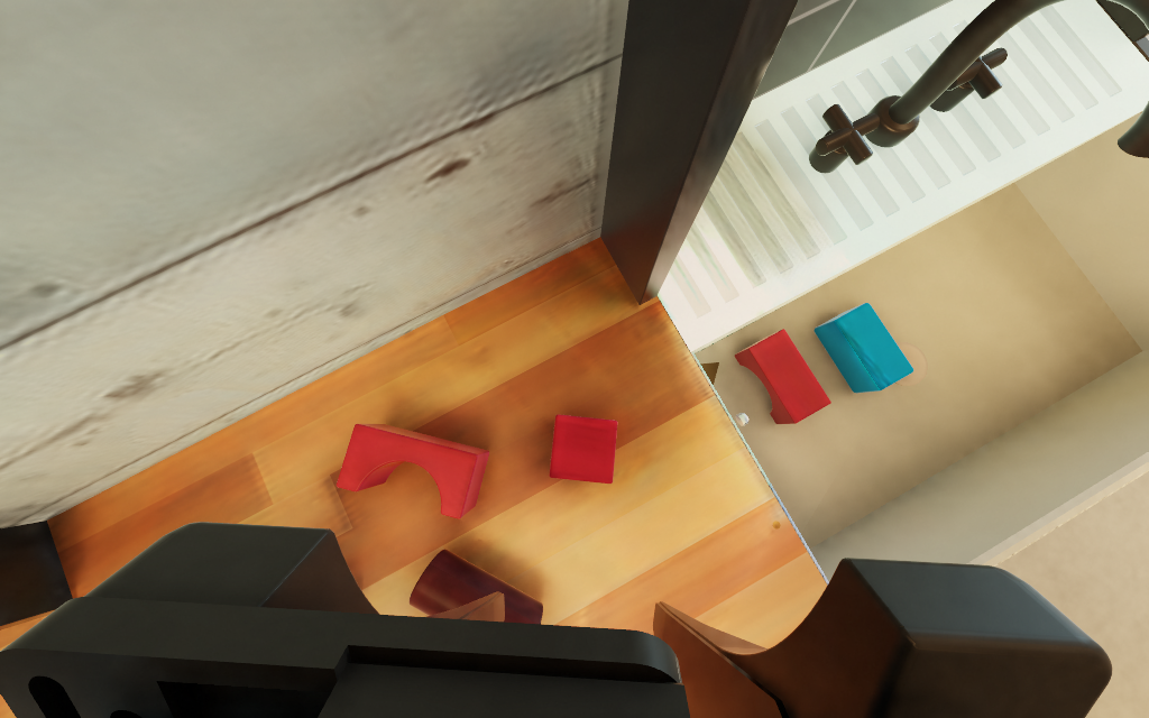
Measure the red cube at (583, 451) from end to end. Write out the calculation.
Real span ≈ 2.9 cm
Opposite edges: (580, 481), (587, 417)
Apparent span = √((587 - 580)² + (481 - 417)²) = 64 px
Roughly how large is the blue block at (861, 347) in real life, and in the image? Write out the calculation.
Real span ≈ 5.8 cm
Opposite edges: (840, 314), (887, 386)
Apparent span = √((887 - 840)² + (386 - 314)²) = 86 px
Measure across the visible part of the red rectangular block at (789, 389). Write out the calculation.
Real span ≈ 6.0 cm
Opposite edges: (759, 341), (806, 417)
Apparent span = √((806 - 759)² + (417 - 341)²) = 89 px
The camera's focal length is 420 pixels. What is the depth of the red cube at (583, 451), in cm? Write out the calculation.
Distance from the camera = focal length · real span / apparent span = 420 · 2.9 / 64 = 19.0 cm
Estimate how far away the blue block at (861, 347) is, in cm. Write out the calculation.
Distance from the camera = focal length · real span / apparent span = 420 · 5.8 / 86 = 28.3 cm
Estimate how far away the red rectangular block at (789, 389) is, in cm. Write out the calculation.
Distance from the camera = focal length · real span / apparent span = 420 · 6.0 / 89 = 28.3 cm
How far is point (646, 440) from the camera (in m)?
0.222
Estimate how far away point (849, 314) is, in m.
0.297
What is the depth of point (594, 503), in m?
0.217
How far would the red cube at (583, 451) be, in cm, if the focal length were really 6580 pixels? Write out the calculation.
Distance from the camera = focal length · real span / apparent span = 6580 · 2.9 / 64 = 298.2 cm
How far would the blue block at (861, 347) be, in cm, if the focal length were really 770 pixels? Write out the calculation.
Distance from the camera = focal length · real span / apparent span = 770 · 5.8 / 86 = 51.9 cm
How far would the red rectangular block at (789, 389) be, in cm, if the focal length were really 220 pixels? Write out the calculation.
Distance from the camera = focal length · real span / apparent span = 220 · 6.0 / 89 = 14.8 cm
